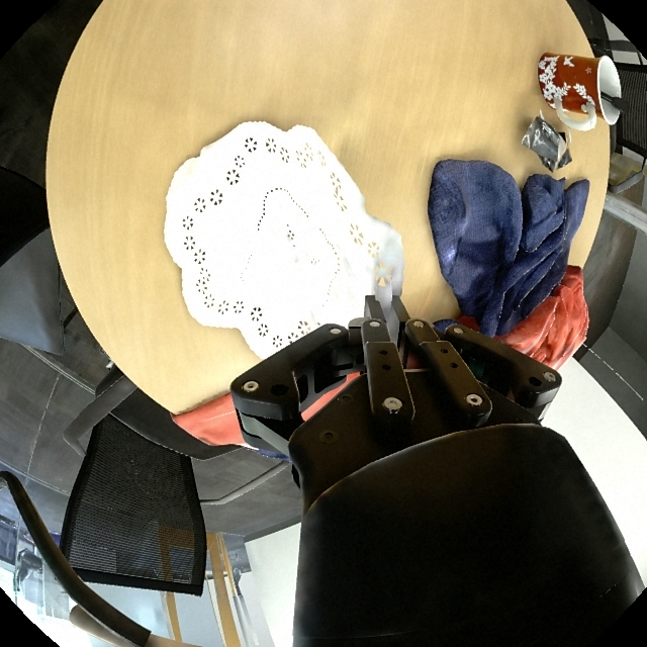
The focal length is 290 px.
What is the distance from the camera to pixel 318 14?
13.3 cm

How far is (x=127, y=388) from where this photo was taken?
43.0 cm

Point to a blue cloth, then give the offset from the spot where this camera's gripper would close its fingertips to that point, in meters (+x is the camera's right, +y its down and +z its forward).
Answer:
(546, 219), offset (0.264, -0.131, 0.113)

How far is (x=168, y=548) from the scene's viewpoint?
0.533m

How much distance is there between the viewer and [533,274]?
0.334m

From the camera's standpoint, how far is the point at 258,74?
0.516 ft

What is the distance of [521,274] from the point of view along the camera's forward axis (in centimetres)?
31.3

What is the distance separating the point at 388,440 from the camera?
72 millimetres

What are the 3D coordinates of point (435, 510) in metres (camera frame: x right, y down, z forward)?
(0.016, 0.026, 0.033)

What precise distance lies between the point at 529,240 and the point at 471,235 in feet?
0.311

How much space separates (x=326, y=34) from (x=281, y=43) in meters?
0.038

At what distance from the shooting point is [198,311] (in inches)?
10.33

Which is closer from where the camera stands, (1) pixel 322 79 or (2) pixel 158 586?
(1) pixel 322 79

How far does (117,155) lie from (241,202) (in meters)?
0.115

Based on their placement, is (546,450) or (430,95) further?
(430,95)

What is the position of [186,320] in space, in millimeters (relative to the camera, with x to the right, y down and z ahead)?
(-138, -3, 267)

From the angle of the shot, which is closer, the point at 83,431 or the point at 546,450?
the point at 546,450

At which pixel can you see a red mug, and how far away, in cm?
[559, 99], 19.2 cm

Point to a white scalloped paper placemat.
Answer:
(280, 269)

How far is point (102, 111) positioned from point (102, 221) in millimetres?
94

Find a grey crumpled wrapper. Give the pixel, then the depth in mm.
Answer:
(534, 139), 220 mm
